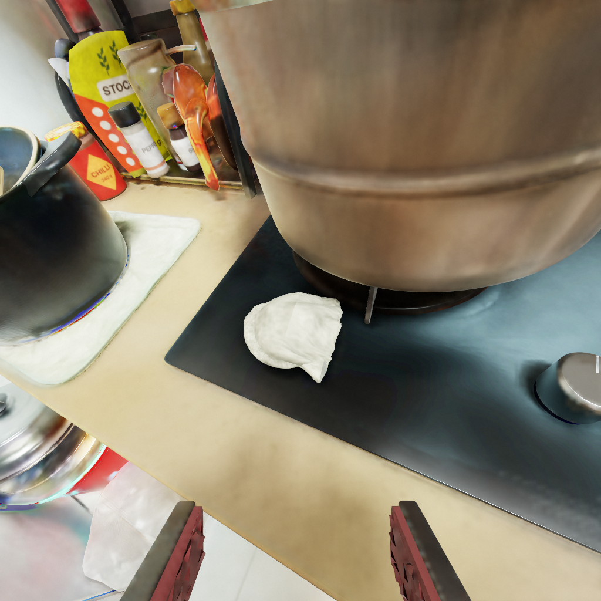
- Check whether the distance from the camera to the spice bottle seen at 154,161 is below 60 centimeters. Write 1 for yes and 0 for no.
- 1
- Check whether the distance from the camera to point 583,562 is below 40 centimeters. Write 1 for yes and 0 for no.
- 1
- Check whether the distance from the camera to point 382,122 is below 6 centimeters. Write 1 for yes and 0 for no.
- 0
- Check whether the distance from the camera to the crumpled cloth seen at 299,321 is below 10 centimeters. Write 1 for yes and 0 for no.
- 0
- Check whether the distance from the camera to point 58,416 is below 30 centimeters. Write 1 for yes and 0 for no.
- 0
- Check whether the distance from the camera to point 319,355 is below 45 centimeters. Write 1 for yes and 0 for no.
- 1
